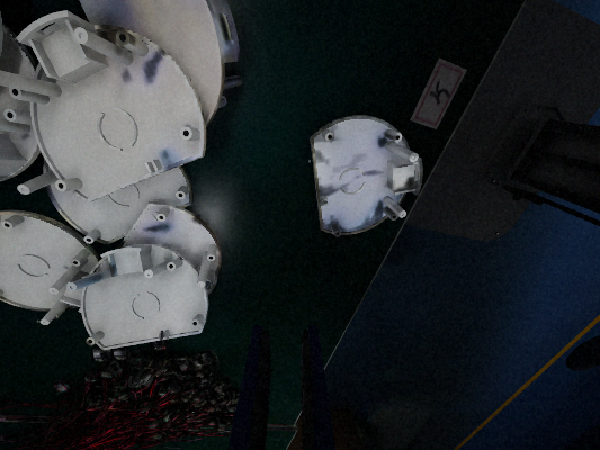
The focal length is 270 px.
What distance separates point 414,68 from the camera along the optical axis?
0.160m

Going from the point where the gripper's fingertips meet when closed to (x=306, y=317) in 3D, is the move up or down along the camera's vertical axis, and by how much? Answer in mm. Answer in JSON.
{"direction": "down", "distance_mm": 34}

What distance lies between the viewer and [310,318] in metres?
0.249

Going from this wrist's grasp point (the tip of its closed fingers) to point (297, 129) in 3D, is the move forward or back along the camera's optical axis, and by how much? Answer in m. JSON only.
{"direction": "forward", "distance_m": 0.056}

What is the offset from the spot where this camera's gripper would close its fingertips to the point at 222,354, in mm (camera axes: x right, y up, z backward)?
(-69, -73, -144)

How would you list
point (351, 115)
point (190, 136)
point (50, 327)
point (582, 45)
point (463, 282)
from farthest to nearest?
point (463, 282) > point (582, 45) > point (50, 327) > point (351, 115) > point (190, 136)

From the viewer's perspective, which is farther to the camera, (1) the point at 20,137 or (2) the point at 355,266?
(2) the point at 355,266

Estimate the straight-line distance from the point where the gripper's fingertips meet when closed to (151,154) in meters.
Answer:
0.109

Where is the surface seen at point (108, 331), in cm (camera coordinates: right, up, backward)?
(-13.1, -7.3, -18.1)

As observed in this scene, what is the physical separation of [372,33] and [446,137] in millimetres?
83

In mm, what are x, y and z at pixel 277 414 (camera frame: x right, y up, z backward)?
(-27, -224, -318)

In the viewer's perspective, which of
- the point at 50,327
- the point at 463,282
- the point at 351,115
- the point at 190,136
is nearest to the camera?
the point at 190,136

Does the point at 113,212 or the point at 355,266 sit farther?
the point at 355,266

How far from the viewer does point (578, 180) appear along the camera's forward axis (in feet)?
1.812

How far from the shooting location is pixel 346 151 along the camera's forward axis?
0.575ft

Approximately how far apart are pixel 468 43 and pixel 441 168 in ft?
1.867

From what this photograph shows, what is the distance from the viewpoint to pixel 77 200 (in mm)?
166

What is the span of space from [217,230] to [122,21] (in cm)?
12.2

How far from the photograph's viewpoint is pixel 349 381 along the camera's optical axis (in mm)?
1676

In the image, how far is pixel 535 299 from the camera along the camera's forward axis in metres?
1.538

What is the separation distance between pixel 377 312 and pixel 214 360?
4.246 ft

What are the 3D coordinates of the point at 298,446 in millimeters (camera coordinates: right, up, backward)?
(-8, -1305, -1586)

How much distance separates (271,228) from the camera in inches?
7.80

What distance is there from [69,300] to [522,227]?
5.300 ft

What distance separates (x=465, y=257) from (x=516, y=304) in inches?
21.87

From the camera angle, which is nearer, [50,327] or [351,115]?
[351,115]

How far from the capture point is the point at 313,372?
0.090 m
